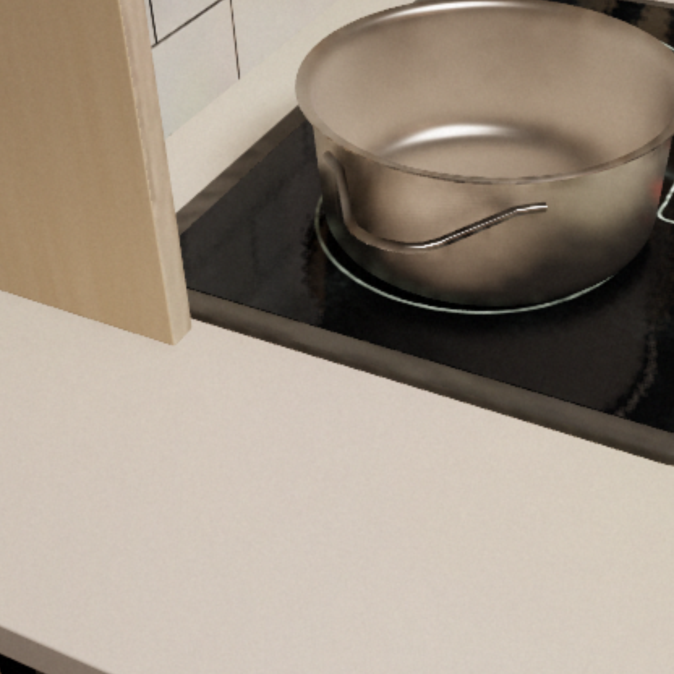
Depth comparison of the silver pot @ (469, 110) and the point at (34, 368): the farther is the silver pot @ (469, 110).
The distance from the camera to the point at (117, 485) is 327 mm.
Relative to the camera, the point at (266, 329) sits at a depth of 368 mm.
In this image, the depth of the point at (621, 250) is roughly 366 mm.
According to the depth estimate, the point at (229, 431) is 340 mm from the camera.
